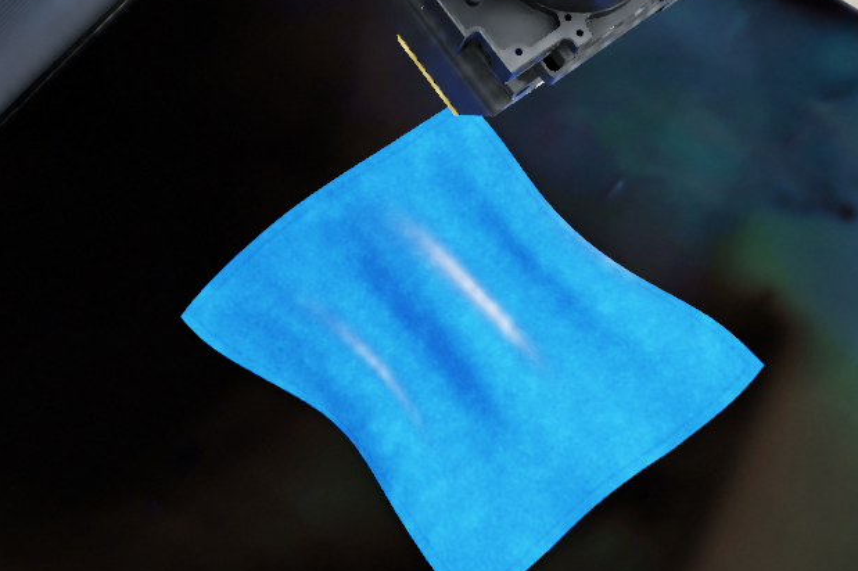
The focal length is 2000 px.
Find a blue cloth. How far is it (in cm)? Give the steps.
Position in the image: (495, 409)
Edge pixels: (359, 450), (579, 234)
Apparent span = √((579 - 359)² + (450 - 234)²) = 308 px
Physical span ≈ 14.1 cm
Distance = focal length · physical span / apparent span = 2000 · 14.1 / 308 = 91.6 cm
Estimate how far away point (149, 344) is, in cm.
89.2
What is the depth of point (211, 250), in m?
0.914
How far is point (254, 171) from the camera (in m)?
0.932
